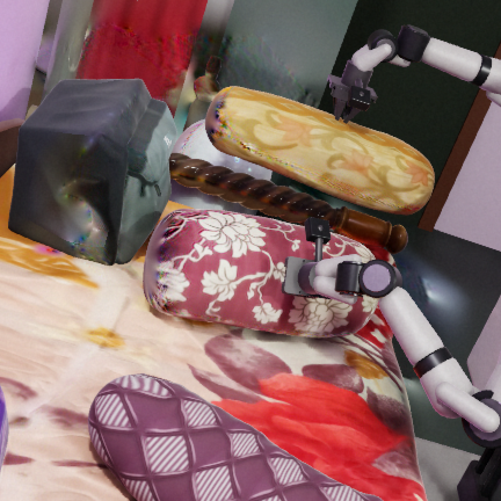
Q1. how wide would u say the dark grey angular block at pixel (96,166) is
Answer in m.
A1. 0.30

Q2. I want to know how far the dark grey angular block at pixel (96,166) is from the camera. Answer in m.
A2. 1.47

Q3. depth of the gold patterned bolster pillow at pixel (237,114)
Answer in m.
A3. 1.64

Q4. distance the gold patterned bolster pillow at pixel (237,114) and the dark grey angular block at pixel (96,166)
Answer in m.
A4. 0.31

